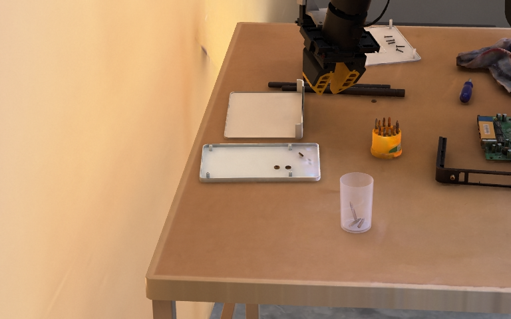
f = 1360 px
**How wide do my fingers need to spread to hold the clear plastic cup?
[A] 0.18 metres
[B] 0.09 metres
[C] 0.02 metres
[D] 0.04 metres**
[D] 0.04 metres

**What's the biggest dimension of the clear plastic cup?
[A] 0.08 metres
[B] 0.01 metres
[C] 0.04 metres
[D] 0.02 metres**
[A] 0.08 metres

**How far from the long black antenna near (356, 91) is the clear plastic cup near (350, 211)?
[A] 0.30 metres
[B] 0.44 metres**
[B] 0.44 metres

